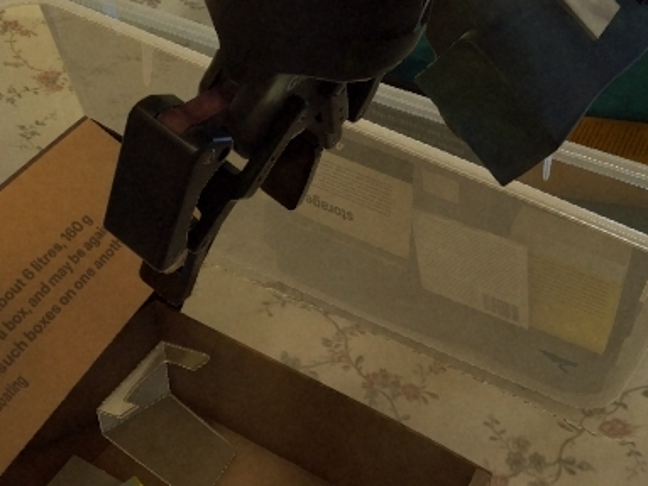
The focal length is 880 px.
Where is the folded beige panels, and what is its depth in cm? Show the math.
Position in the image: (200, 449)
Endpoints: (128, 374), (233, 455)
Span in pixels = sqrt((233 - 128)**2 + (455 - 374)**2) = 133 px
Physical span ~ 9.2 cm
Depth = focal length * physical span / span in pixels = 880 * 9.2 / 133 = 60.9 cm
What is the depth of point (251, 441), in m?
0.625
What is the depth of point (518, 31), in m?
0.222
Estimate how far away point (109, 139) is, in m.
0.504
